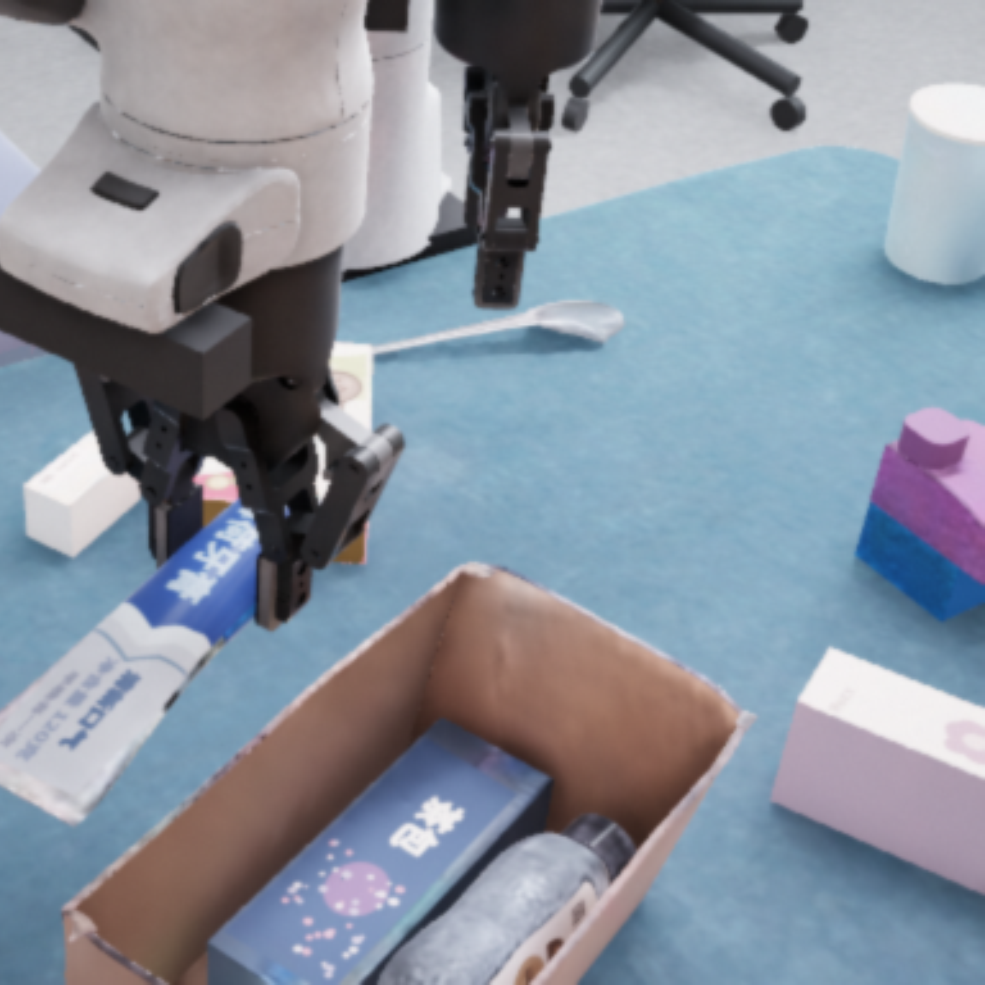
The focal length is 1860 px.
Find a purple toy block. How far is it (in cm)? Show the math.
Pixel: (929, 568)
Edge pixels: (862, 528), (969, 609)
Size in the image = √((969 - 862)² + (609 - 528)²) = 134 px
Real size ≈ 7.0 cm
Depth = focal length × real size / size in the image = 1860 × 7.0 / 134 = 97.2 cm
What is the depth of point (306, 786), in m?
0.787
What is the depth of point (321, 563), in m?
0.676
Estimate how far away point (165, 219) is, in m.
0.562
